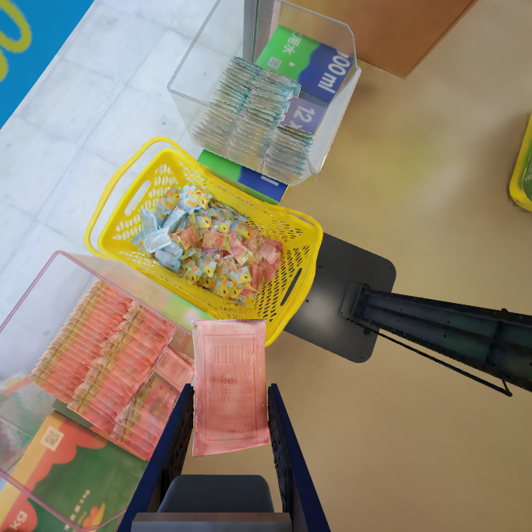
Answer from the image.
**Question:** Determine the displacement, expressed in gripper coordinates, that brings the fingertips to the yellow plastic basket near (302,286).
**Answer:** 0.149 metres to the right, 0.024 metres up, 0.308 metres forward

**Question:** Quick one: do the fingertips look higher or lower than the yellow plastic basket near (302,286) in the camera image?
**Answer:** lower

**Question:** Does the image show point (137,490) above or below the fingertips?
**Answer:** below

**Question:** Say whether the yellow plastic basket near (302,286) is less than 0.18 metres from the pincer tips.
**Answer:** no

